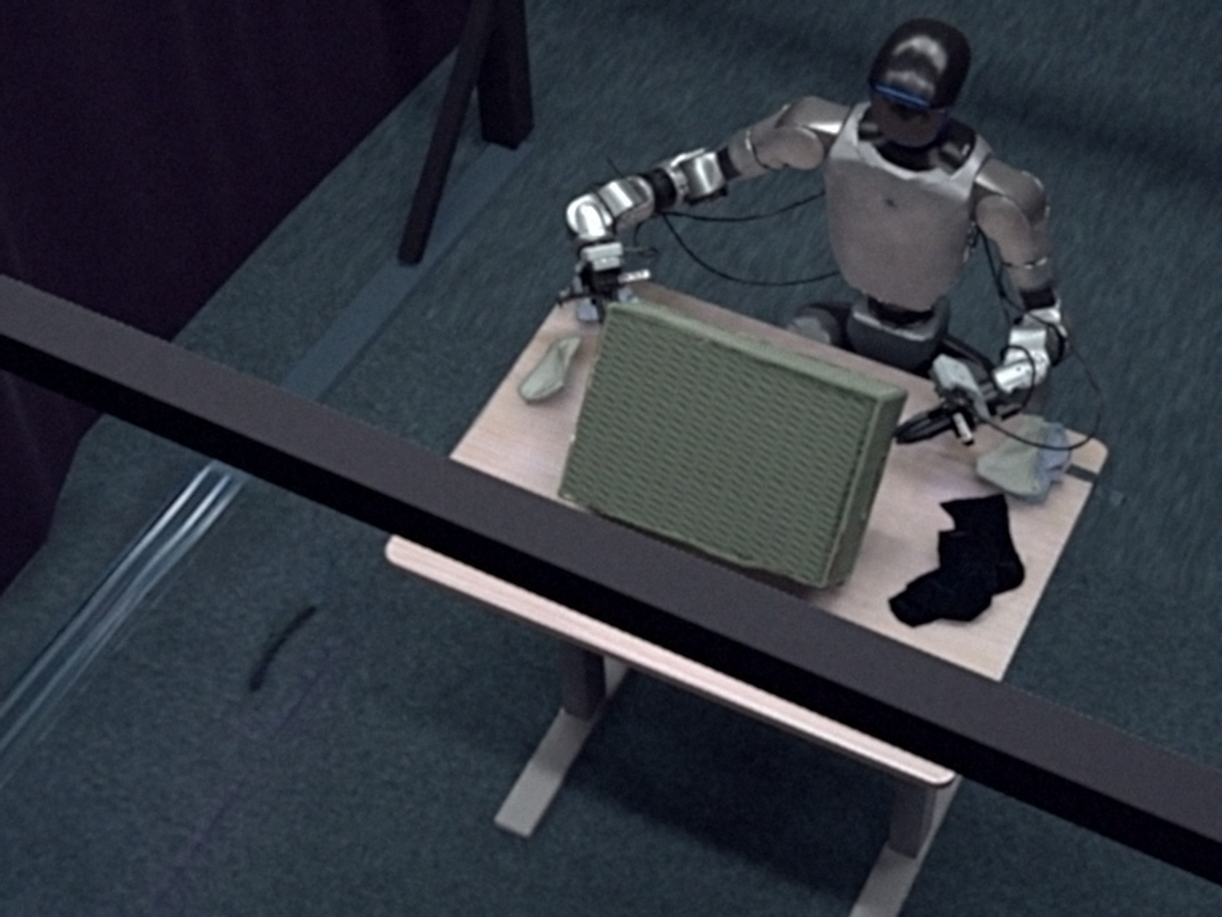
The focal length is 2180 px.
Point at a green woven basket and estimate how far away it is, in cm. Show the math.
Position in the image: (727, 403)
Edge pixels: (584, 396), (876, 494)
Span in pixels = √((876 - 584)² + (494 - 396)²) = 308 px
Physical span ≈ 39.3 cm
Depth = focal length × physical span / span in pixels = 2180 × 39.3 / 308 = 278.2 cm
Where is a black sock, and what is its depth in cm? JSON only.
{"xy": [942, 585], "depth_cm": 278.4}
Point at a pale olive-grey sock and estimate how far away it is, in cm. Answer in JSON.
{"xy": [1011, 475], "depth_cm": 289.3}
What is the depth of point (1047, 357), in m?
2.741
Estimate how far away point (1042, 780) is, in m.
1.102
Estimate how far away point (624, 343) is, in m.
2.770
